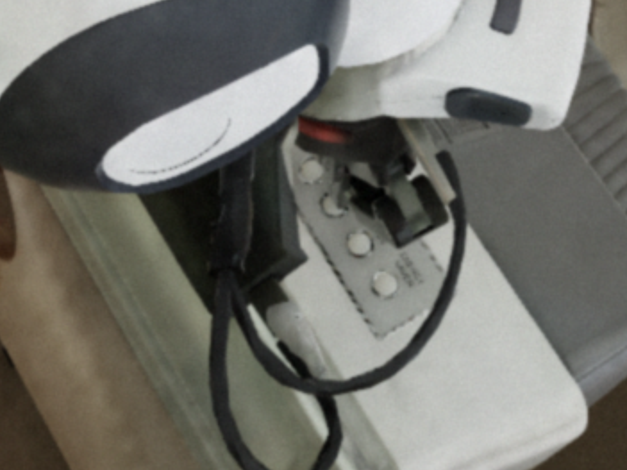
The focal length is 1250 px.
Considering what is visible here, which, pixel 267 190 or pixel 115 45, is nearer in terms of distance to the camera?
pixel 115 45

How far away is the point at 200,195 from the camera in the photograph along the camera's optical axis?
1.479 ft

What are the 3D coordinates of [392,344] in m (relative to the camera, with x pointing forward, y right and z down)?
(0.636, 0.040, 0.055)

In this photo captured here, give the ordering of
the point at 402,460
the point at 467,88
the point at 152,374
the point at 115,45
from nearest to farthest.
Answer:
the point at 115,45 < the point at 467,88 < the point at 402,460 < the point at 152,374

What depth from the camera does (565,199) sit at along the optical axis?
72.2cm

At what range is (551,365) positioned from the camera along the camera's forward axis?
0.631m

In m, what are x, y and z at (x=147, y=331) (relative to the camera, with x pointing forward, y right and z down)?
(0.772, -0.102, 0.059)

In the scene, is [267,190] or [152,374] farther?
[152,374]

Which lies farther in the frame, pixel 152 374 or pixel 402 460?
pixel 152 374

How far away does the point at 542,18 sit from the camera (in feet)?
1.446

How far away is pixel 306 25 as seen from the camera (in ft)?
1.110

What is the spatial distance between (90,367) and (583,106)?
0.413 meters

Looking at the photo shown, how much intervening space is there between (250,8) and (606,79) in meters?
0.680

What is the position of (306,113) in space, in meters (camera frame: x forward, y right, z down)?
(0.457, -0.003, -0.044)

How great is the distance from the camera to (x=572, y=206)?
0.721 metres

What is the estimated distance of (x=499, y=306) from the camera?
2.102ft

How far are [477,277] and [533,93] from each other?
0.224 meters

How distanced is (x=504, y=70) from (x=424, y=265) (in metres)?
0.228

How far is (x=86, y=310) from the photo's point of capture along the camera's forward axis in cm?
85.0

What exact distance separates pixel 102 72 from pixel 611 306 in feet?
1.439

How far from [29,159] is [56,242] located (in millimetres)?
514

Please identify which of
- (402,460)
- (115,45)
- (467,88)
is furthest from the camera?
(402,460)

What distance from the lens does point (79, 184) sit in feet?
1.166
